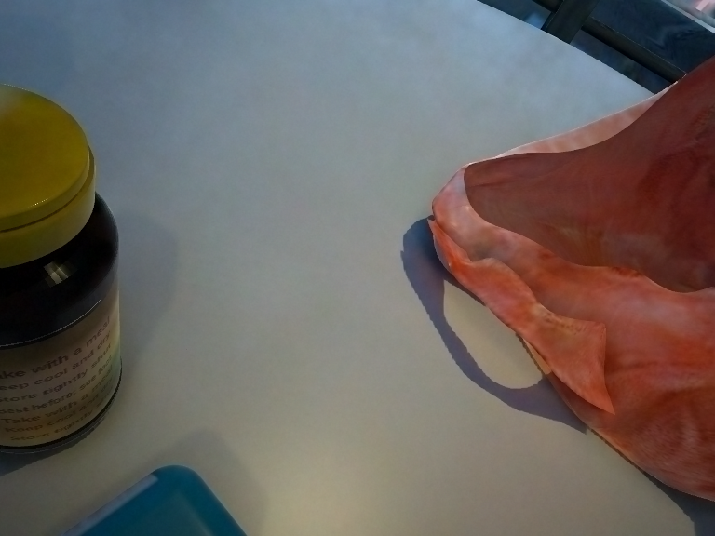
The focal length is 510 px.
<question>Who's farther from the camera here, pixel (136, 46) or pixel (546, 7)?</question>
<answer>Pixel (546, 7).</answer>
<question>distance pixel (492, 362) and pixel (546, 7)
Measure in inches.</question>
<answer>42.7 inches.</answer>
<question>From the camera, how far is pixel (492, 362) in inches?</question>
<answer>9.8 inches.</answer>
